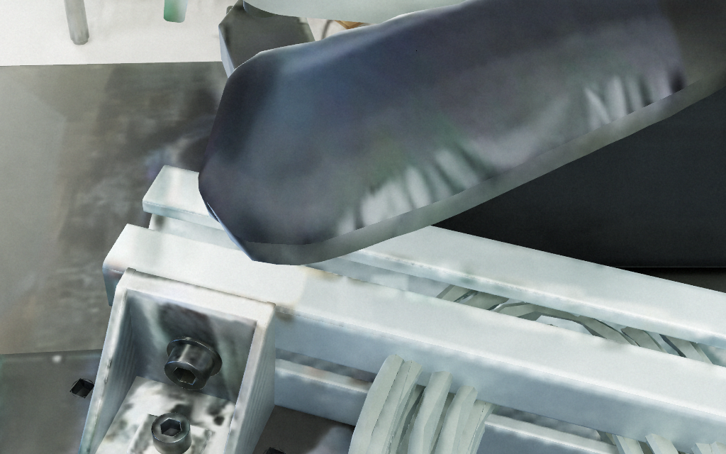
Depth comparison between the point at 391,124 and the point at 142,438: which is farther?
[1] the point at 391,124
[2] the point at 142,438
2

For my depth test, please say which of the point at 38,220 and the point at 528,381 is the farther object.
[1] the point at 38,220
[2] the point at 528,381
1

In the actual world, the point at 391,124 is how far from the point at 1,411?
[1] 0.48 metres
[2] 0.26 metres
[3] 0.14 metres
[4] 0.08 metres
3

